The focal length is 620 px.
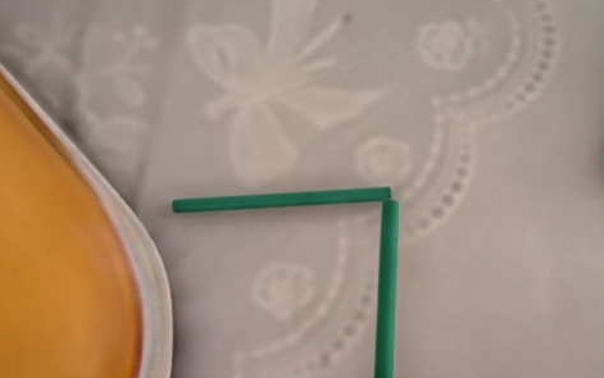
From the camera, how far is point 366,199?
0.694 feet

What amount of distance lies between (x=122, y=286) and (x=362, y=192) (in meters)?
0.081

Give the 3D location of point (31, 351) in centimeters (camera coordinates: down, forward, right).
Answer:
(4.2, 16.7, -6.9)

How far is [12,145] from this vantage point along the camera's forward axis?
19.4cm

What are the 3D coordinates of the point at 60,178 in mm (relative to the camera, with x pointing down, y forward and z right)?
(-3, 195, -71)

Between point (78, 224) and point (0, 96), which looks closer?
point (78, 224)

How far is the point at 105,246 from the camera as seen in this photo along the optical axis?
18.6cm

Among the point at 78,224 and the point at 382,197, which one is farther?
the point at 382,197

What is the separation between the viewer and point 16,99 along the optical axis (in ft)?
0.697

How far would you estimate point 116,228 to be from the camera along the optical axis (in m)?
0.194

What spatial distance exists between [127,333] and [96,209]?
39mm

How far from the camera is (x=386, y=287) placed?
0.158 meters

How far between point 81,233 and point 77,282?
0.59 inches

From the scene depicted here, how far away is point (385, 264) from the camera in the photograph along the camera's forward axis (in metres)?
0.160

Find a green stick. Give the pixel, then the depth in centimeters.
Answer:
[387, 295], 15.8 centimeters

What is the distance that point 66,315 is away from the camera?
0.172 metres

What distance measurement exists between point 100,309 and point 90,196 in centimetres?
3.8
